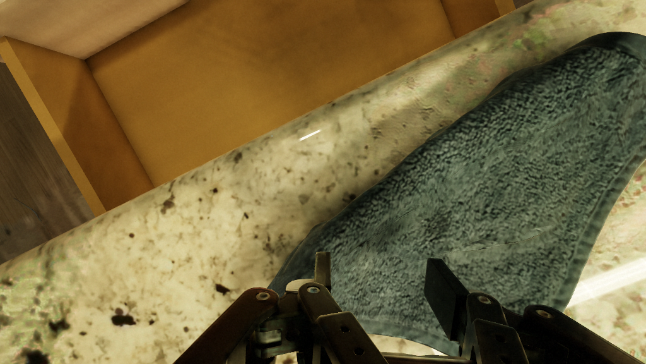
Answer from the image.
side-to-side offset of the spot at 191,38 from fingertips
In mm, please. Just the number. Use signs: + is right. -184
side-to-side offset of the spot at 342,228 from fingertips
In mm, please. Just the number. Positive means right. -18
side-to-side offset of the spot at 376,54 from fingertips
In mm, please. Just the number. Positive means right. 28
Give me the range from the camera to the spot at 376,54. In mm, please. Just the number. 337
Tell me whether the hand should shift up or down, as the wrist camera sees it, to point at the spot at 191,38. up
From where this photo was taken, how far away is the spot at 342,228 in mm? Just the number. 167
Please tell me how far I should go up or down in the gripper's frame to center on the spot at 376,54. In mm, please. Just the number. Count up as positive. 163
